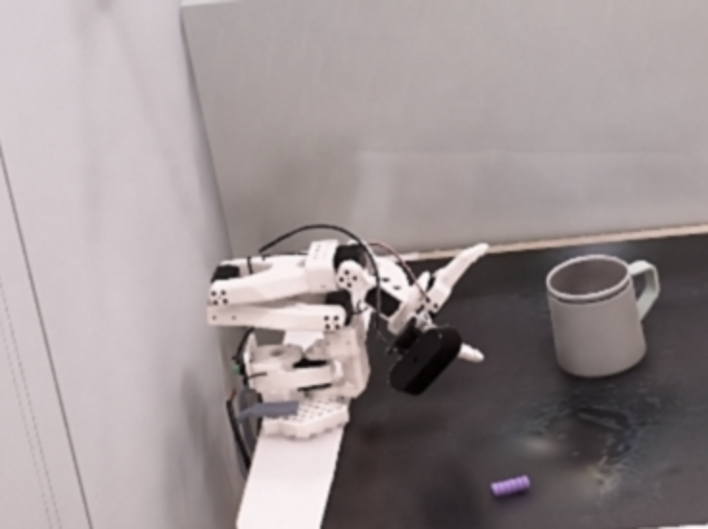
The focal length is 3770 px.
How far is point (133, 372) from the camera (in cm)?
372.8
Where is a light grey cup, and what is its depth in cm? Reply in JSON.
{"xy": [580, 317], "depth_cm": 383.0}
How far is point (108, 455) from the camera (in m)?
3.607
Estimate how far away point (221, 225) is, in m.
4.170
